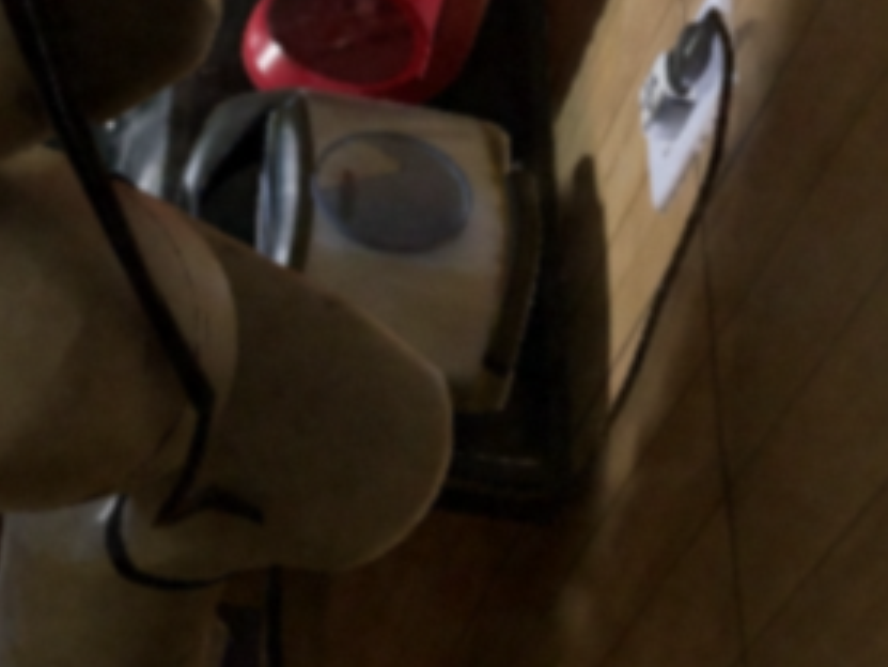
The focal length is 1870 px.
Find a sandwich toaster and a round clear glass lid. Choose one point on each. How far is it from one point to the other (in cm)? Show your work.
Sandwich toaster: pixel (440, 322), depth ≈ 115.4 cm
Round clear glass lid: pixel (431, 184), depth ≈ 120.3 cm
Offset across the image ≈ 9.3 cm
Depth offset = 120.3 − 115.4 = 4.9 cm
Total distance = √(offset across the image² + depth offset²) = √(9.3² + 4.9²) = 10.5 cm
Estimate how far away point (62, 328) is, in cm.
48.7
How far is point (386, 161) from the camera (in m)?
1.208
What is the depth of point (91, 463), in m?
0.532
